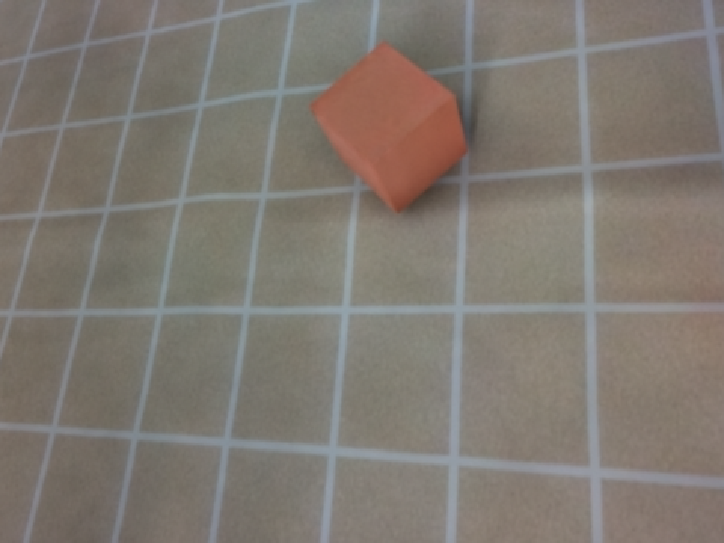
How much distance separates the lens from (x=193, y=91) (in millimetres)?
291

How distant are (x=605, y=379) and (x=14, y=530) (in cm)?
21.5

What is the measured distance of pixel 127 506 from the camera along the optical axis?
23.0 centimetres

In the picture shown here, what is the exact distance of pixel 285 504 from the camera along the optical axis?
212mm

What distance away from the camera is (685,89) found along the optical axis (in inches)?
8.58

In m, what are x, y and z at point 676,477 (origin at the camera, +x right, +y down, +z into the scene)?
(0.083, 0.054, 0.181)

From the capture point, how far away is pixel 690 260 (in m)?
0.199

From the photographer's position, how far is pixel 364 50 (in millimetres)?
267

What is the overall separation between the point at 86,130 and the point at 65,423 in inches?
5.40

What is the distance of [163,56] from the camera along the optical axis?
12.07 inches

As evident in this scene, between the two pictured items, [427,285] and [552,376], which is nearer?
[552,376]

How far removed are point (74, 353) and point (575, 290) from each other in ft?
0.625

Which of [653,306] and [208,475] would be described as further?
[208,475]

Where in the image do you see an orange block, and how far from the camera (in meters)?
[408,142], 0.209 meters

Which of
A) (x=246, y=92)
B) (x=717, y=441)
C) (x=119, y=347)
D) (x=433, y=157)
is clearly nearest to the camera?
(x=717, y=441)

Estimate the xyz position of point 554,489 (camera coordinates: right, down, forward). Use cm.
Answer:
(5.4, 6.1, 18.9)

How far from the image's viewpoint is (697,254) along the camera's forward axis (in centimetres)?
19.9
